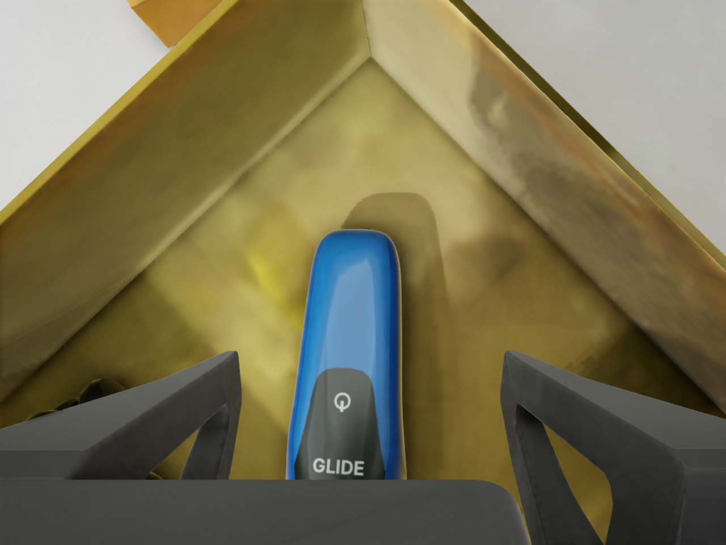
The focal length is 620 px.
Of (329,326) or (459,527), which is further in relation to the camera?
(329,326)

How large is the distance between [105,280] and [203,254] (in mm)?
45

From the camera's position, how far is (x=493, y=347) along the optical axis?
0.282 metres

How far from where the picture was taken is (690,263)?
0.183m

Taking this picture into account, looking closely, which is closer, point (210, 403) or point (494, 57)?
point (210, 403)

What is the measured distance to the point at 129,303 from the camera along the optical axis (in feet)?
0.979

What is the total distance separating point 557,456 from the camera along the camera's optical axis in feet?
0.906

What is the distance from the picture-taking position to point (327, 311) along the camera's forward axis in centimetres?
25.7

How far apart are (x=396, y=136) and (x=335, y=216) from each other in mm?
47

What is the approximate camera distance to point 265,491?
0.070 metres

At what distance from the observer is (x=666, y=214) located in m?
0.173

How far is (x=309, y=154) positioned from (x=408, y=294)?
0.081 m

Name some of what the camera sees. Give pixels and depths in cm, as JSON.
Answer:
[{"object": "blue electric shaver", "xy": [366, 354], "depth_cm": 25.1}]

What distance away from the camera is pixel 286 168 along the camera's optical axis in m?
0.297

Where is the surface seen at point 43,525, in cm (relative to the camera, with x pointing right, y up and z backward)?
(-3.4, -2.7, -6.7)

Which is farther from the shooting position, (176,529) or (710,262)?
(710,262)

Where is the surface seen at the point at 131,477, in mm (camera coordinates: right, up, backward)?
(-33, -29, -88)

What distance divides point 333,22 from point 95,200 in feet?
0.368
